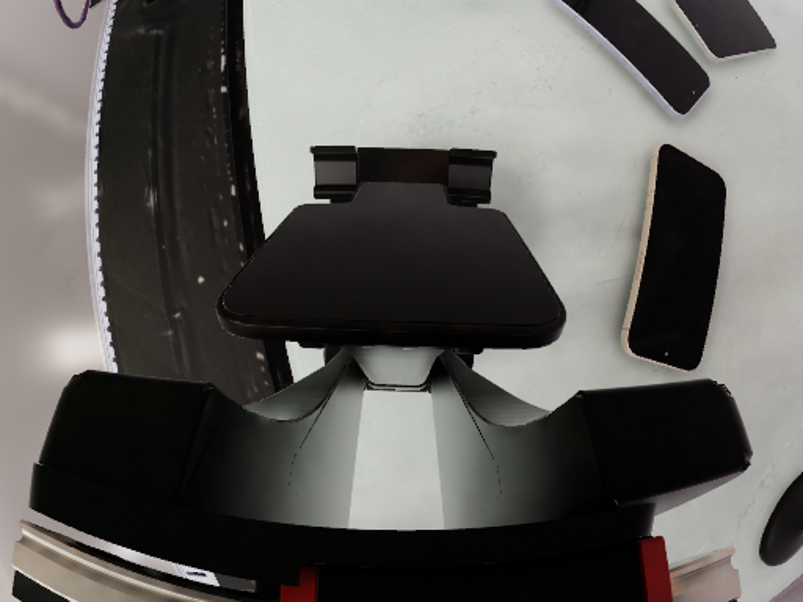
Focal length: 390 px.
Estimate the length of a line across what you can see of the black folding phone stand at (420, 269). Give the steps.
Real span ≈ 6.3 cm
Edge pixels: (241, 267), (543, 271)
Span in pixels = √((543 - 241)² + (271 - 267)²) = 302 px
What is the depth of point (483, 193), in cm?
13.7
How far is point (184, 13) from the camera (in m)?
0.22
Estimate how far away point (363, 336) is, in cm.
6.1
